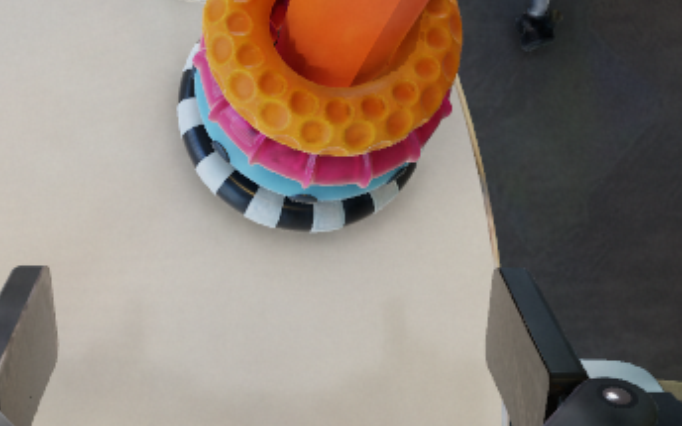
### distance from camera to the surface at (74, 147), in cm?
36.8 centimeters.

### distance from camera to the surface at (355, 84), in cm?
29.9 centimeters.

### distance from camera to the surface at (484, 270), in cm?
39.1 centimeters.

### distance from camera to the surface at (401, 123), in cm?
29.2 centimeters.

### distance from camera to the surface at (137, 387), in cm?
35.2 centimeters.

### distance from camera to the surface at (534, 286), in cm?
16.8 centimeters.

